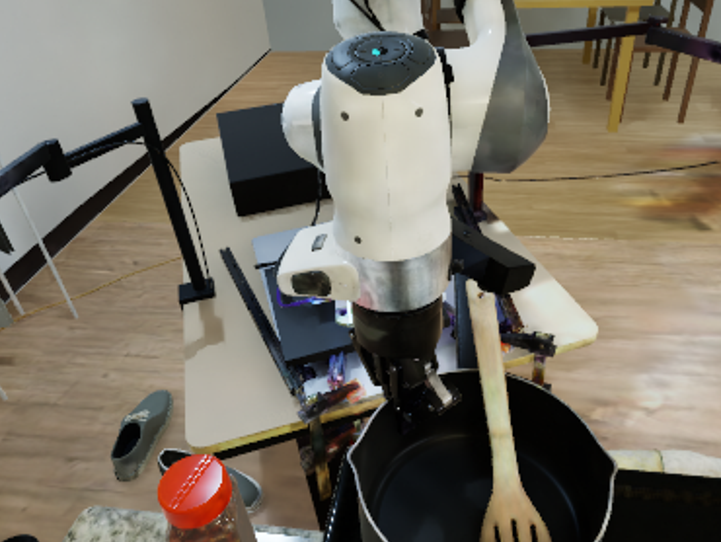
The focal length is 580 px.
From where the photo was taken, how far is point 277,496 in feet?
5.26

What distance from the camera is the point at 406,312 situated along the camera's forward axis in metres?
0.43

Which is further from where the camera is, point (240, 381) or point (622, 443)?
point (622, 443)

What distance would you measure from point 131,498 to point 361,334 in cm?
144.7

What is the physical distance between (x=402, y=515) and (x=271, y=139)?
1070mm

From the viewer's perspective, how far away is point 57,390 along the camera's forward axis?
2.00 m

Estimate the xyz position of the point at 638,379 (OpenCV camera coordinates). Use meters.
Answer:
(0.880, 0.342, 1.796)

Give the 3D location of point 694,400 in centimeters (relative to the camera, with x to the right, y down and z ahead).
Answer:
(101.3, 39.2, 170.9)

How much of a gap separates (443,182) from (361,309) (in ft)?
0.40

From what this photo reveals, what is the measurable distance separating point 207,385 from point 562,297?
61.1 centimetres

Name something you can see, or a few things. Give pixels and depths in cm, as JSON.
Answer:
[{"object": "wooden utensil", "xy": [507, 486], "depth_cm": 49.2}, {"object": "grey shoe", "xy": [133, 433], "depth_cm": 176.3}]

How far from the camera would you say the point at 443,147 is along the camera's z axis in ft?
1.20

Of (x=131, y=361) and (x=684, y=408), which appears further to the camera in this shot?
(x=131, y=361)

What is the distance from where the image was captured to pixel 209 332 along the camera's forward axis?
1.02 meters

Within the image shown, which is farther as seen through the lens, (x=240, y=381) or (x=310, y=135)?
(x=240, y=381)

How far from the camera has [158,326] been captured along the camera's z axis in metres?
2.21

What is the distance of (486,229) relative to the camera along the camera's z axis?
119.3 cm

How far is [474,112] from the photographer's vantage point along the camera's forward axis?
1.375ft
